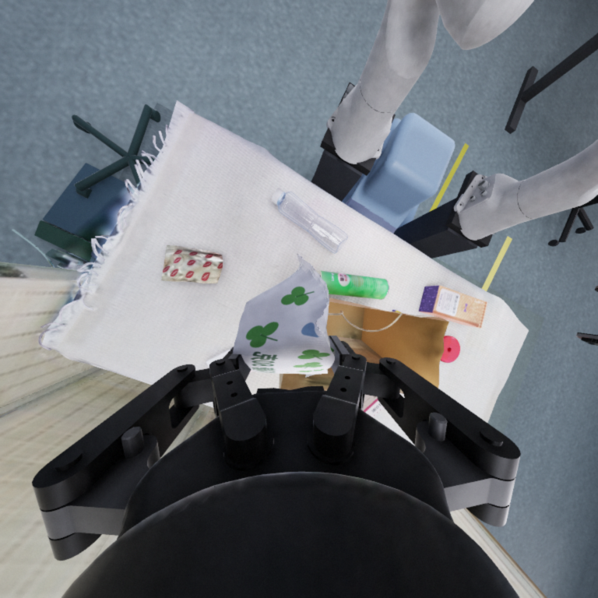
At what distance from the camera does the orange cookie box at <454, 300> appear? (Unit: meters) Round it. About 0.57 m.
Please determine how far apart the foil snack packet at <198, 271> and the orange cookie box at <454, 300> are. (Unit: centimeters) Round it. About 77 cm.
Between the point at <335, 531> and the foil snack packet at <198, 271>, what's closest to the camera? The point at <335, 531>.
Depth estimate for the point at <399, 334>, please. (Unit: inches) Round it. About 16 in.
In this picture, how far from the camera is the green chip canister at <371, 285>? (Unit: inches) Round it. About 20 in.
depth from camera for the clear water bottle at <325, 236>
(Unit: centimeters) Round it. About 49 cm.
